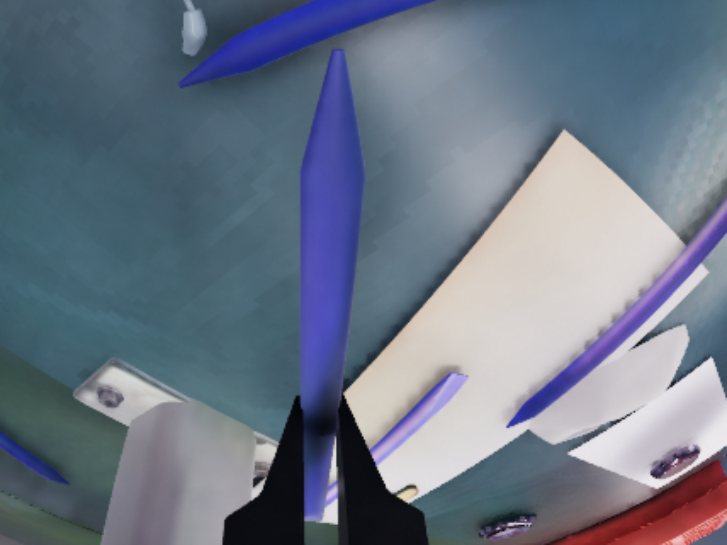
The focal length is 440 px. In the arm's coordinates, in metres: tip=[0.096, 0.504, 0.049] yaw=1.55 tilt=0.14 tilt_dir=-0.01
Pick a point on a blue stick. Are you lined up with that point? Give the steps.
Blue stick: pixel (693, 253)
Spot straight below the gripper: (315, 279)
Gap right in the picture: about 0.129 m
Gap up in the picture: about 0.018 m
Picture right, in the arm's axes = (cos(yaw), sin(yaw)) = (cos(1.55), sin(1.55)) = (0.021, 1.000)
Picture up, in the arm's axes = (-sin(yaw), cos(yaw)) = (-1.000, 0.021)
Move = gap right * picture right + gap up * picture up = 0.129 * (0.021, 1.000) + 0.018 * (-1.000, 0.021) = (-0.015, 0.129) m
Target = tip + move = (0.096, 0.504) + (-0.015, 0.129) = (0.081, 0.633) m
Distance to move = sqrt((-0.015)^2 + 0.129^2) = 0.130 m
Lined up (within 0.02 m)? 0.130 >= 0.02, so no
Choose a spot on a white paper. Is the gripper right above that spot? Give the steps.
White paper: pixel (697, 423)
Spot straight below the gripper: (315, 279)
Gap right in the picture: about 0.284 m
Gap up in the picture: about -0.143 m
Picture right, in the arm's axes = (cos(yaw), sin(yaw)) = (cos(1.55), sin(1.55)) = (0.021, 1.000)
Picture up, in the arm's axes = (-sin(yaw), cos(yaw)) = (-1.000, 0.021)
Move = gap right * picture right + gap up * picture up = 0.284 * (0.021, 1.000) + (-0.143) * (-1.000, 0.021) = (0.149, 0.281) m
Target = tip + move = (0.096, 0.504) + (0.149, 0.281) = (0.245, 0.785) m
Distance to move = sqrt(0.149^2 + 0.281^2) = 0.318 m
Lined up (within 0.02 m)? 0.318 >= 0.02, so no
